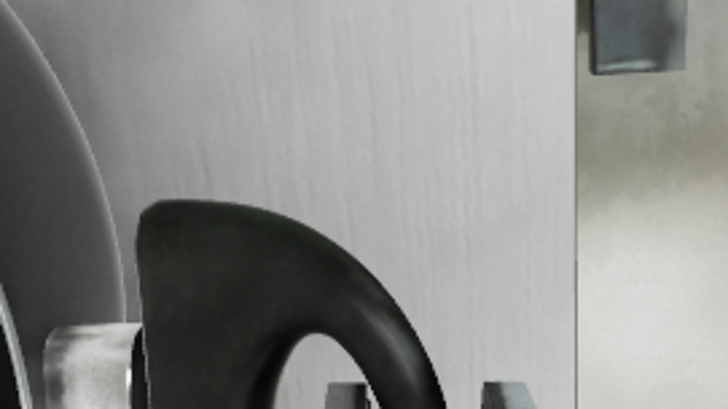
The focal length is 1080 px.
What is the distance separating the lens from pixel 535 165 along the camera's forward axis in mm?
278

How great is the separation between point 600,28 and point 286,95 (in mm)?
840

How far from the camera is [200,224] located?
0.584ft

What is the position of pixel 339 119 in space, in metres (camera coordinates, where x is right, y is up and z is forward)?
(-0.006, 0.021, 0.277)

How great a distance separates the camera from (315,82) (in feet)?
0.90

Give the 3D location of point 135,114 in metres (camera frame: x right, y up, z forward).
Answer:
(-0.058, 0.022, 0.278)

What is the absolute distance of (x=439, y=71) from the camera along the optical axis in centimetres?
27.3

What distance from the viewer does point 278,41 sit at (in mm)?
273

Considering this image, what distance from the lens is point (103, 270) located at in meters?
0.23

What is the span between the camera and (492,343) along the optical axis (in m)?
0.29

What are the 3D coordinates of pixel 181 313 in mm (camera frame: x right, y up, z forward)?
(-30, -18, 178)

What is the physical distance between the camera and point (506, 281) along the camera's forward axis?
0.933ft

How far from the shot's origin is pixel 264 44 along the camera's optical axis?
273 millimetres
